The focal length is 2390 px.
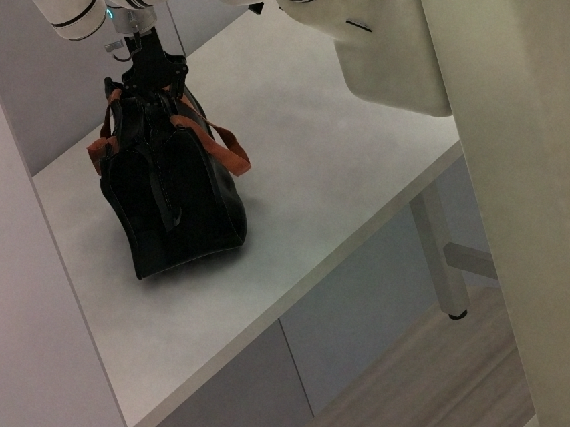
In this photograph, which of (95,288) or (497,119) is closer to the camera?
(497,119)

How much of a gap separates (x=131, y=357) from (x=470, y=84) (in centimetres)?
59.8

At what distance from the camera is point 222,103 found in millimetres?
3577

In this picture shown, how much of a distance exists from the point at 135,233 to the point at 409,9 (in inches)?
22.16

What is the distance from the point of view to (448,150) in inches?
129.81

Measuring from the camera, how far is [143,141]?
316.6 centimetres

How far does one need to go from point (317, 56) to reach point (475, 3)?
88.7 centimetres

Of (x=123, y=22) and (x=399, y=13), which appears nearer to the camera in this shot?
(x=399, y=13)

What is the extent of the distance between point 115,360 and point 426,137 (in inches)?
22.22

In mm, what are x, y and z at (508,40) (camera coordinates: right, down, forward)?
(256, -199, 2744)

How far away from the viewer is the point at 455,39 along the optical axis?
280.5 cm

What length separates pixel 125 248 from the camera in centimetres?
331.6

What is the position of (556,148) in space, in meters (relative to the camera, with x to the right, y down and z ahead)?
(0.318, -0.076, 2.811)

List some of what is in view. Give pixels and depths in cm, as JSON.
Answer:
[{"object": "black bag", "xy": [188, 193], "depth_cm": 315.7}]

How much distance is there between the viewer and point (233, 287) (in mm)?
3161

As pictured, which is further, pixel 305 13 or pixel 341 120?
pixel 341 120

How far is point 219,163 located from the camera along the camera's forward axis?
335.8 centimetres

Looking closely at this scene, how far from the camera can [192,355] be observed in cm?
305.9
